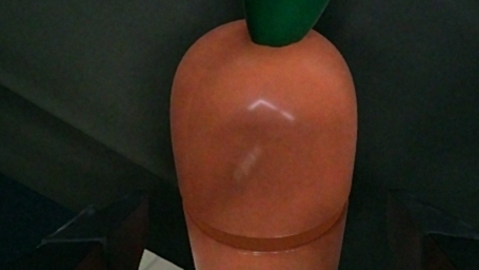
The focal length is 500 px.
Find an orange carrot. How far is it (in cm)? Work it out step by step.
Pixel: (275, 148)
Endpoints: (170, 101), (356, 101)
Apparent size = 356 − 170 = 186 px
Physical size ≈ 3.6 cm
Distance = focal length × physical size ÷ apparent size = 500 × 3.6 ÷ 186 = 9.7 cm
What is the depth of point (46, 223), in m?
1.154
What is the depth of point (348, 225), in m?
0.150
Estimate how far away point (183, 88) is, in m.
0.094
